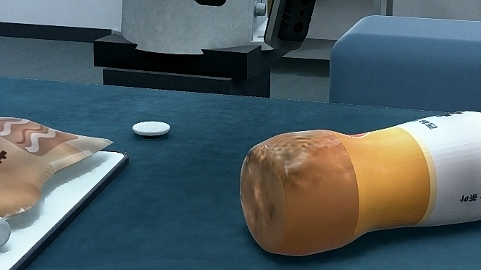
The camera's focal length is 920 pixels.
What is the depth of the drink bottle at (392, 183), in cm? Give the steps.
Actual size ≈ 5.7 cm
Edges: (385, 128), (399, 228)
Apparent size = sqrt((399 - 385)^2 + (228 - 128)^2) = 101 px
Depth = focal length * actual size / apparent size = 920 * 5.7 / 101 = 51.9 cm
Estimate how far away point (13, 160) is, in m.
0.567
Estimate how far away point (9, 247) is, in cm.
49.5
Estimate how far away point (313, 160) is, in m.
0.483
